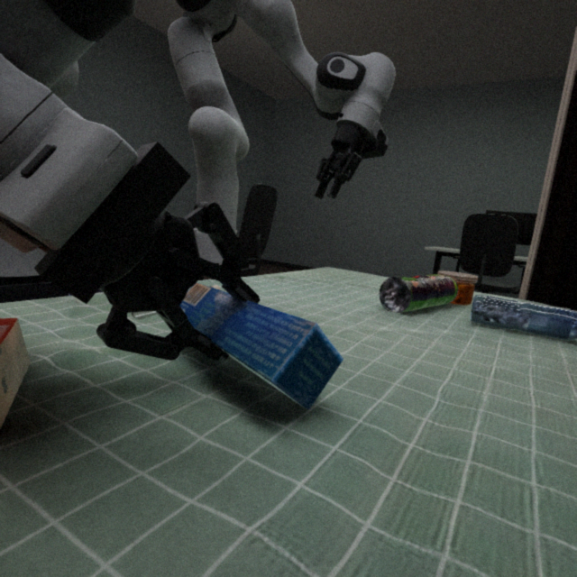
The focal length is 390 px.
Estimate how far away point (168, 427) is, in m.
0.263
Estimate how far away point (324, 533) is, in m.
0.188
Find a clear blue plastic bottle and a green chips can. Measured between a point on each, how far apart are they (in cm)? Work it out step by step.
Clear blue plastic bottle: at (531, 320), depth ≈ 63.1 cm
Green chips can: at (436, 286), depth ≈ 75.8 cm
Gap across the image ≈ 11.9 cm
Depth gap = 75.8 − 63.1 = 12.7 cm
Straight-line distance = √(gap across the image² + depth gap²) = √(11.9² + 12.7²) = 17.4 cm
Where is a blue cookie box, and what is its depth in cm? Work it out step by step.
Position in the image: (261, 348)
Edge pixels: (239, 363), (276, 310)
Span in the image = √((276 − 239)² + (363 − 310)²) = 65 px
Real span ≈ 5.1 cm
Distance = focal length × real span / span in the image = 390 × 5.1 / 65 = 30.6 cm
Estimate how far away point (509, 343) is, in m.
0.574
